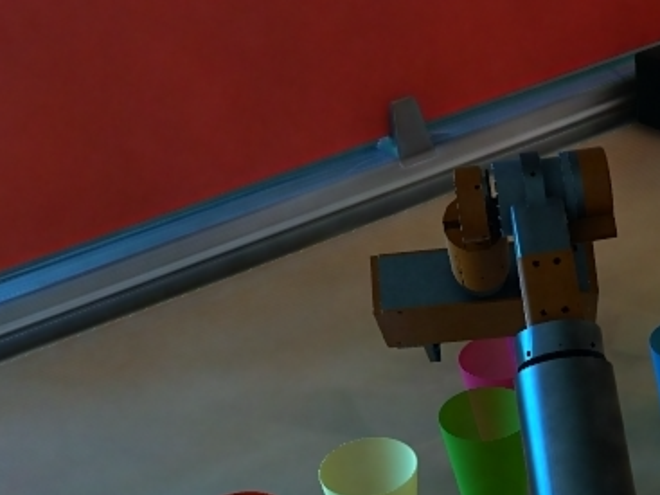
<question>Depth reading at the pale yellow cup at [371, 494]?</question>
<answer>Around 1.0 meters.</answer>
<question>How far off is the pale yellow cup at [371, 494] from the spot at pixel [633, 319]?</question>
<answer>Around 0.4 meters.</answer>
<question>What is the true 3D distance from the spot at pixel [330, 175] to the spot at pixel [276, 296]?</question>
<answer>Around 0.2 meters.</answer>
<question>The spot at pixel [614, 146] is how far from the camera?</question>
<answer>Around 1.7 meters.</answer>
